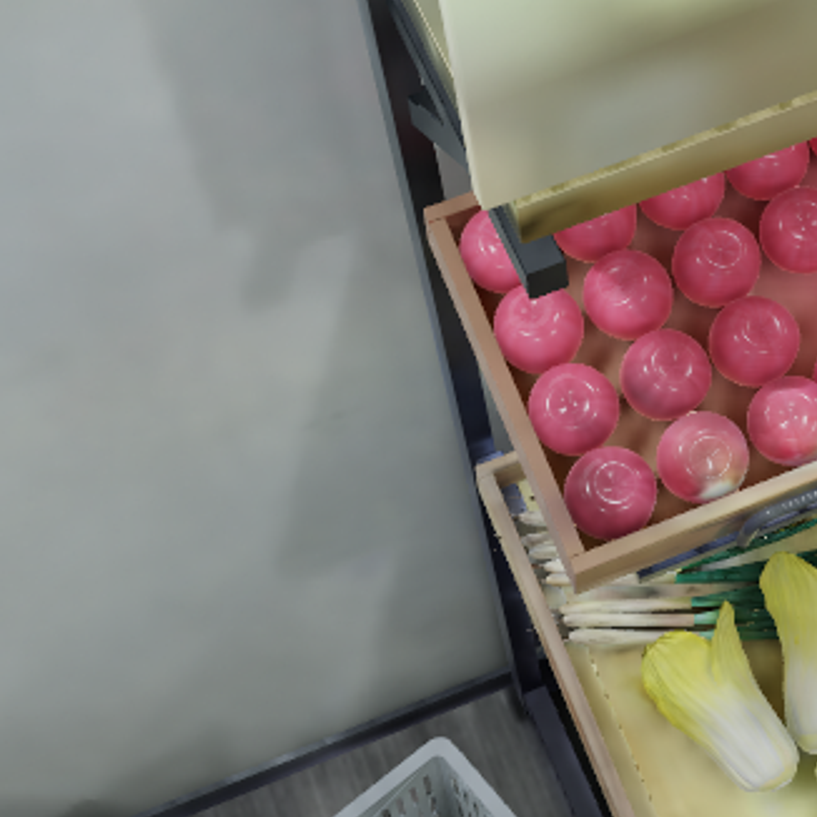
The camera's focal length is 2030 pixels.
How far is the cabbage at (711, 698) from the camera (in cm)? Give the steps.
True span ≈ 17.2 cm
Opposite edges: (681, 631), (753, 791)
Span in the image = √((753 - 681)² + (791 - 631)²) = 175 px
Depth = focal length × true span / span in the image = 2030 × 17.2 / 175 = 199.5 cm
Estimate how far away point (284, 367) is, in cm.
200.5
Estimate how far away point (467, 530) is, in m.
2.408
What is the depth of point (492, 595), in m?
2.564
